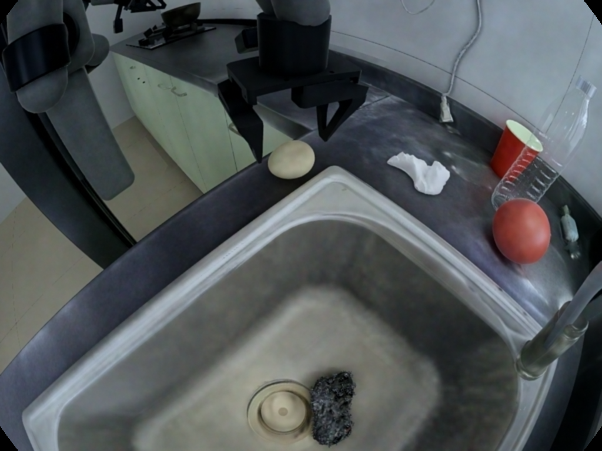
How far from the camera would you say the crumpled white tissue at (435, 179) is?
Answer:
Its depth is about 275 mm.
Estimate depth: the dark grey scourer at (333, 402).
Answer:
Roughly 259 mm.
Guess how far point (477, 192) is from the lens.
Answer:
Roughly 294 mm.
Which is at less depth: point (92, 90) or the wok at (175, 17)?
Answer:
Going with point (92, 90).
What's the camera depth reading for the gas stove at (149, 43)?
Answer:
896 mm from the camera.
